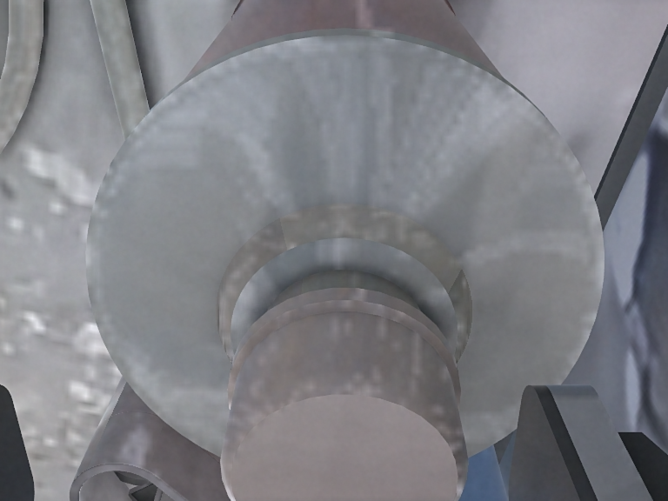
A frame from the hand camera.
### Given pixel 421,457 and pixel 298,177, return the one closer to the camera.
Pixel 421,457 sits closer.

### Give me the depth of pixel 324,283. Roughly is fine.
10 centimetres, roughly.

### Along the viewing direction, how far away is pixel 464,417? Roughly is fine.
13 centimetres, roughly.

